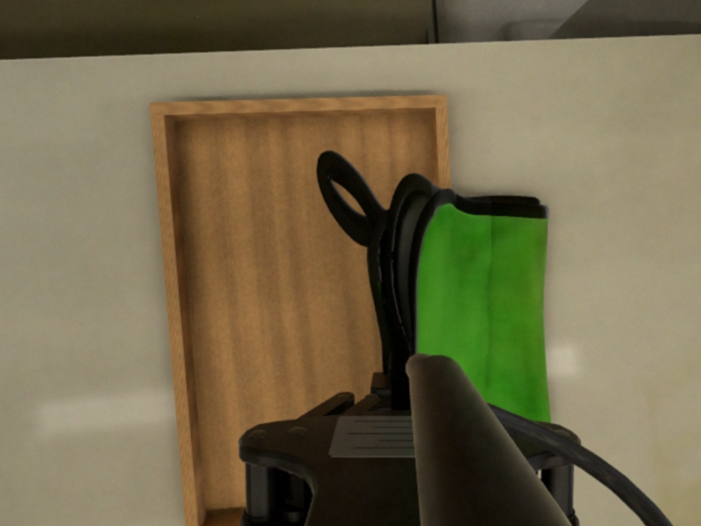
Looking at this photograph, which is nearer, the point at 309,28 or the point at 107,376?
the point at 107,376

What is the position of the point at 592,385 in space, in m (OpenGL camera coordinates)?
(0.188, -0.095, -0.338)

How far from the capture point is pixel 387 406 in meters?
0.157

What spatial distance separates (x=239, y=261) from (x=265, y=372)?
3.12 inches

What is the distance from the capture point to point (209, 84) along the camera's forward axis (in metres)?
0.318

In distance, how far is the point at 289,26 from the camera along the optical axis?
3.681 ft

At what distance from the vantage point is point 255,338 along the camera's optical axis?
1.061 ft

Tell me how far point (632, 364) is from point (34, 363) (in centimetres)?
43.5

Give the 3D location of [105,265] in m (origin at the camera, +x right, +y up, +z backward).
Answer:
(-0.166, -0.001, -0.326)

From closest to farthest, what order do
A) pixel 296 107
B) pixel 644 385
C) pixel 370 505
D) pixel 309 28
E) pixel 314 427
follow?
pixel 370 505 < pixel 314 427 < pixel 296 107 < pixel 644 385 < pixel 309 28

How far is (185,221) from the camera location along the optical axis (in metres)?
0.317

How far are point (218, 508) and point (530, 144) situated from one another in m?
0.344

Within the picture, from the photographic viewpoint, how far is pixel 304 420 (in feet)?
0.431

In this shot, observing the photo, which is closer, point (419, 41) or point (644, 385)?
point (644, 385)

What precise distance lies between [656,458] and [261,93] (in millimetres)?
410

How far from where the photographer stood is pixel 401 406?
6.63 inches

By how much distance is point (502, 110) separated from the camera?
32.2 cm
